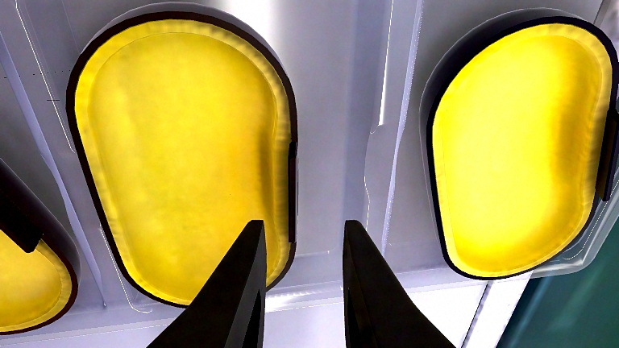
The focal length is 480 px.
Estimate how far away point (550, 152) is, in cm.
13.0
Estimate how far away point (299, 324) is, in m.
0.175
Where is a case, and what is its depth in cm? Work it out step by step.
Position in the image: (167, 131)
Endpoints: (83, 173), (297, 130)
Apparent size = √((297 - 83)² + (173 - 130)²) = 218 px
True size ≈ 4.6 cm
Depth = focal length · true size / apparent size = 480 · 4.6 / 218 = 10.1 cm
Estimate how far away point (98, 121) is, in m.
0.098
